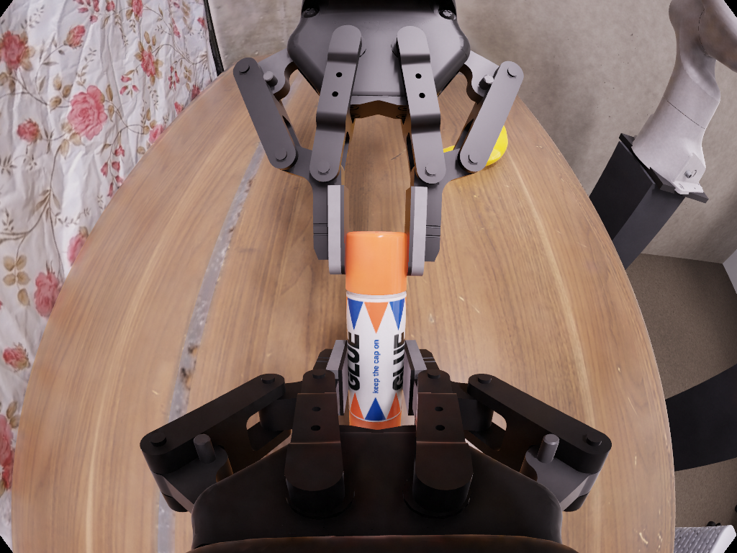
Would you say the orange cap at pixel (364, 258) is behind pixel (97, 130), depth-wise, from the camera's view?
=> No
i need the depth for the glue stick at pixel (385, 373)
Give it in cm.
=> 13.2 cm
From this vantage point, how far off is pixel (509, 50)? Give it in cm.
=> 69.0 cm
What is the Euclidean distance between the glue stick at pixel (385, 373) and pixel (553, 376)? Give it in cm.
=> 18.3 cm
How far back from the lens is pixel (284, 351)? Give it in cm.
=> 24.5 cm
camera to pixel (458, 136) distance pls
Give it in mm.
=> 423 mm
